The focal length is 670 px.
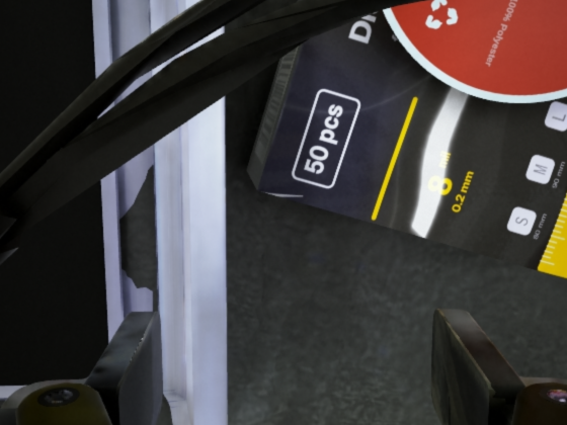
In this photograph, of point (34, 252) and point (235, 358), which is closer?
point (34, 252)

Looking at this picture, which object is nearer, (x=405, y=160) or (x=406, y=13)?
(x=406, y=13)

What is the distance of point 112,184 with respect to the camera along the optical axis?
277mm

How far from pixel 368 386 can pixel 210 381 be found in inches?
6.17

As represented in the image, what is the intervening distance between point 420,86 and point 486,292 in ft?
0.407

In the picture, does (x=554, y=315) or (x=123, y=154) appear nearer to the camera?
(x=123, y=154)

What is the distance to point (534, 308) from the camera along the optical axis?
1.034 ft

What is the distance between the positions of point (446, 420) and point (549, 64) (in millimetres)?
123

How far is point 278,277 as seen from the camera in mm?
300

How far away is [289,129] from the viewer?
230 mm

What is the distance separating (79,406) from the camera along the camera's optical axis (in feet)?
0.304

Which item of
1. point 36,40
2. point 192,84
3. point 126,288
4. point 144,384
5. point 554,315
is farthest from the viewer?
point 554,315

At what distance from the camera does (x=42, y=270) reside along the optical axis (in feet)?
0.922

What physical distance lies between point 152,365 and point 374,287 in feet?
0.615

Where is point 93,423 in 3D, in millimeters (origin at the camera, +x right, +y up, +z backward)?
(-25, -28, -88)

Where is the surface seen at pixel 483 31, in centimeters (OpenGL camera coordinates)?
(6.0, 5.5, -20.1)

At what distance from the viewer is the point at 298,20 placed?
0.053 meters

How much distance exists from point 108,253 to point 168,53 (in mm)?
232

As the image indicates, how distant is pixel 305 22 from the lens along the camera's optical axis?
53 mm

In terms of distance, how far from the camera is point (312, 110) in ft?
0.750

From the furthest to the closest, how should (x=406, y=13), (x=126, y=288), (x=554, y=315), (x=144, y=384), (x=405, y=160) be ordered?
(x=554, y=315) → (x=126, y=288) → (x=405, y=160) → (x=406, y=13) → (x=144, y=384)

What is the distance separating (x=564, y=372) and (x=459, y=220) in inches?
5.18

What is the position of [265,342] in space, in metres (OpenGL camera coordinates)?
(-0.008, -0.060, -0.306)
